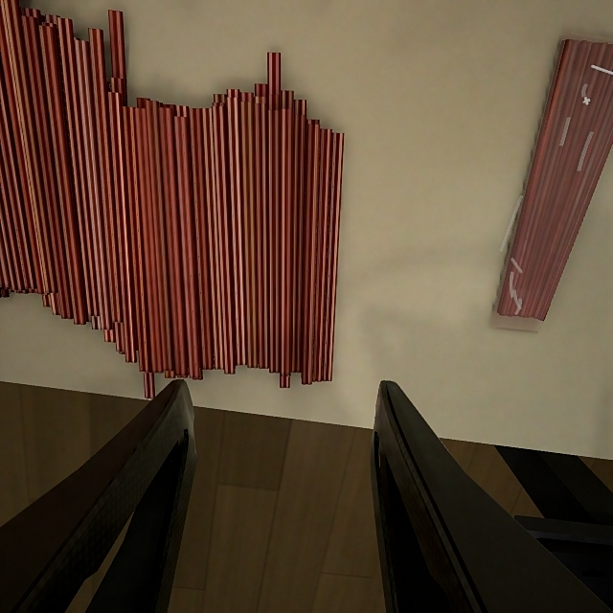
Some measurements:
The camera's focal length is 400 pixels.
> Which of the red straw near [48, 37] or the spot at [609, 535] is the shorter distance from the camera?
It looks like the red straw near [48, 37] is nearer.
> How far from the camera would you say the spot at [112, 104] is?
Looks like 0.175 meters.
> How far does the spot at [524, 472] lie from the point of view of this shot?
It's about 0.399 meters away.
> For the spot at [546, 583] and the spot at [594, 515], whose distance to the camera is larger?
The spot at [594, 515], I'd say.
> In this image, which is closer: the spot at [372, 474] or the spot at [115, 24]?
The spot at [372, 474].
